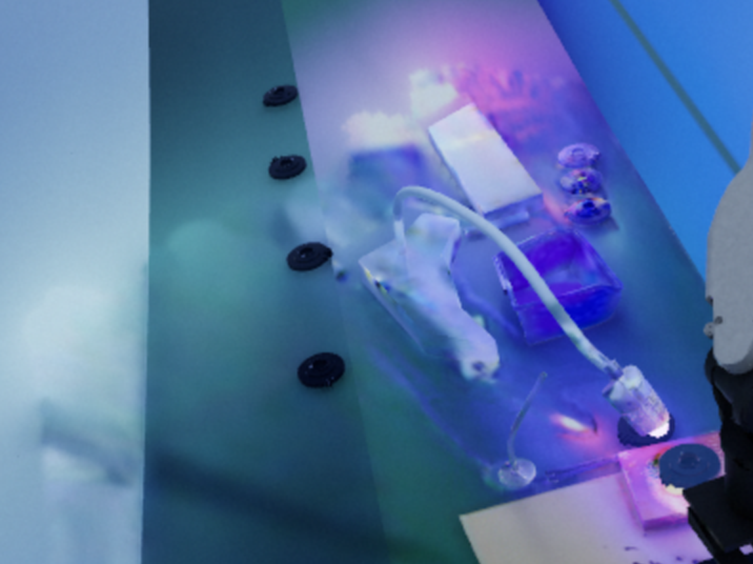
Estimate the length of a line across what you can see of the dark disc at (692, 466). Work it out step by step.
Actual size: about 5.3 cm
Edge pixels: (660, 466), (720, 466)
Size in pixels = 720 - 660 = 60 px
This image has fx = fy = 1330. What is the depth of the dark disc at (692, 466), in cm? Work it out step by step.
Depth = focal length * actual size / size in pixels = 1330 * 5.3 / 60 = 117.5 cm
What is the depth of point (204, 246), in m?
1.753
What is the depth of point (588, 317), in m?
1.421
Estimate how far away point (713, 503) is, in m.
1.001
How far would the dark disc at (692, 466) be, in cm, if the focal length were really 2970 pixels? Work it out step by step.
Depth = focal length * actual size / size in pixels = 2970 * 5.3 / 60 = 262.4 cm
